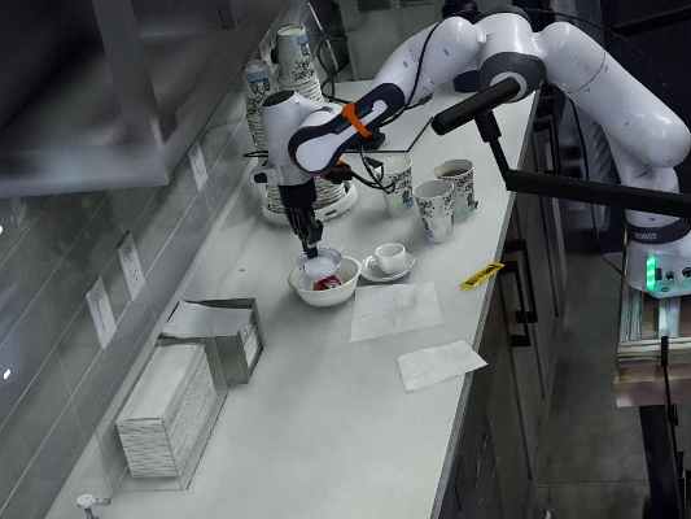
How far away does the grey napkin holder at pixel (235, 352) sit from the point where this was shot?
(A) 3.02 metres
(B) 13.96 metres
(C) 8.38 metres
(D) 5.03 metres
A
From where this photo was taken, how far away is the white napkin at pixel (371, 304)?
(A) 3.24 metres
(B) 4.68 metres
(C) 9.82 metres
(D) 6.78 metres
A
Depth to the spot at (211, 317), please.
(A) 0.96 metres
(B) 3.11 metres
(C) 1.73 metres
B
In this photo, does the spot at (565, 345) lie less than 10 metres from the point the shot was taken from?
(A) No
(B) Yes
B
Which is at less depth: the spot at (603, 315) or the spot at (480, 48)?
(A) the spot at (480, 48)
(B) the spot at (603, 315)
A
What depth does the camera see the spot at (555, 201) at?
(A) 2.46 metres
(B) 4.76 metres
B
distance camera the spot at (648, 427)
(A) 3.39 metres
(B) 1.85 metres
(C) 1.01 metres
A
